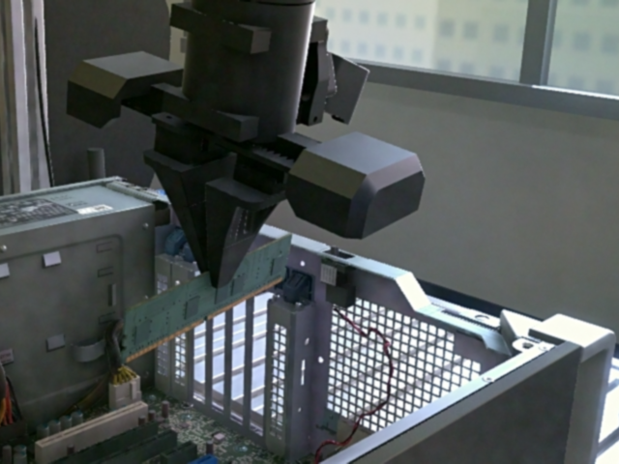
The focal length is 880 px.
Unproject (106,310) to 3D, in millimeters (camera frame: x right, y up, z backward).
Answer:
(-147, -57, -641)

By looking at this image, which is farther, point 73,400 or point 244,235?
point 73,400

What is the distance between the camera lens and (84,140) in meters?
1.971

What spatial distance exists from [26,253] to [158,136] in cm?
19.0

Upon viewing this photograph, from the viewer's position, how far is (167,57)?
2081mm

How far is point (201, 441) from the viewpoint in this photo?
610mm

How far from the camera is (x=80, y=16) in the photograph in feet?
6.034

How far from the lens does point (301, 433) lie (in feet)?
1.957

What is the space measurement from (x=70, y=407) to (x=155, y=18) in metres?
1.515

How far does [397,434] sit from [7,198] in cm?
39.7

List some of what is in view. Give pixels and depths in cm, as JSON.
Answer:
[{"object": "green memory module", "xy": [253, 275], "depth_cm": 50.0}]

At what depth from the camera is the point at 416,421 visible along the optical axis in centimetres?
35.2

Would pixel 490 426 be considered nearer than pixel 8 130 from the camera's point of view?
Yes

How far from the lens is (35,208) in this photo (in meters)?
0.622

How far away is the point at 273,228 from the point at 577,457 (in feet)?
0.774

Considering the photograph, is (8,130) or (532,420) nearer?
(532,420)

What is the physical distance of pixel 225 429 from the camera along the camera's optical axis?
627 mm

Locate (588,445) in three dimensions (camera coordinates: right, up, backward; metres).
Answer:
(0.147, -0.112, -0.469)
